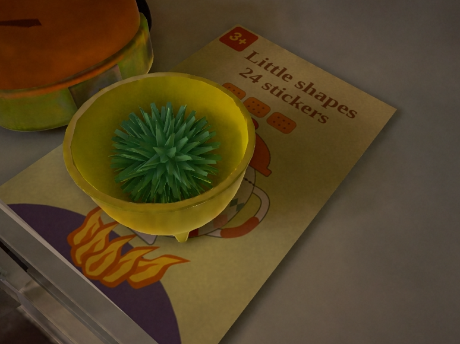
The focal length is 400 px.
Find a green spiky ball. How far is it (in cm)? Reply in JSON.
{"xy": [169, 157], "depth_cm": 13.5}
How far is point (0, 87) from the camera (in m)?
0.149
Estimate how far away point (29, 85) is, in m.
0.151
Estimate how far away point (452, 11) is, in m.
0.265
